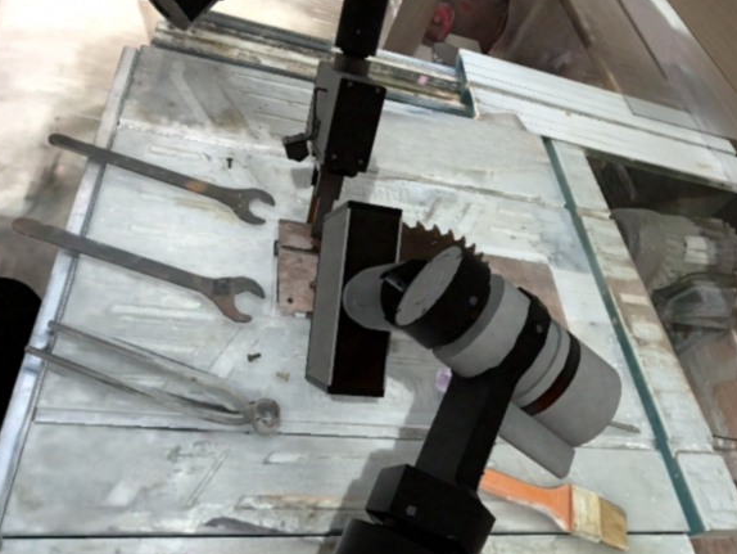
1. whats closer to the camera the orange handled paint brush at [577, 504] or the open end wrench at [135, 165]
the orange handled paint brush
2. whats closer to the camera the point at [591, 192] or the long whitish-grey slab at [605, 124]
the point at [591, 192]
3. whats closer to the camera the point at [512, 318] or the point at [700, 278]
the point at [512, 318]
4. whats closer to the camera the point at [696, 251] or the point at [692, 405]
the point at [692, 405]
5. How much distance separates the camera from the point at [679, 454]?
25.0 in
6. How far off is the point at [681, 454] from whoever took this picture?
25.0 in
